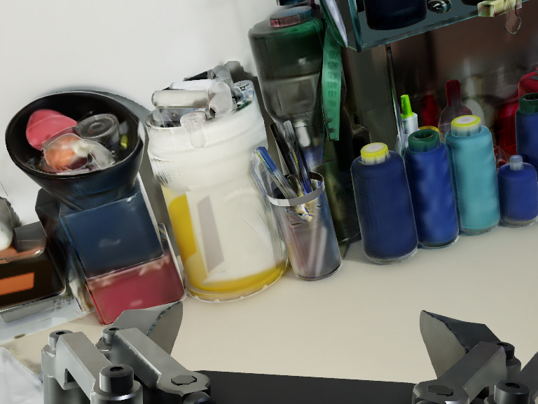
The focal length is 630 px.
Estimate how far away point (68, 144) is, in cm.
55.9
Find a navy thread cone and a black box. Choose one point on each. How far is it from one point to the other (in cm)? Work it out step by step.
Navy thread cone: at (378, 185), depth ≈ 57.7 cm
Black box: at (35, 300), depth ≈ 61.9 cm
Difference across the image ≈ 34.6 cm
Depth difference = 61.9 - 57.7 = 4.2 cm
Straight-line distance = sqrt(difference across the image^2 + depth difference^2) = sqrt(34.6^2 + 4.2^2) = 34.9 cm
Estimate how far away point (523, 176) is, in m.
0.596
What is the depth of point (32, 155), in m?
0.579
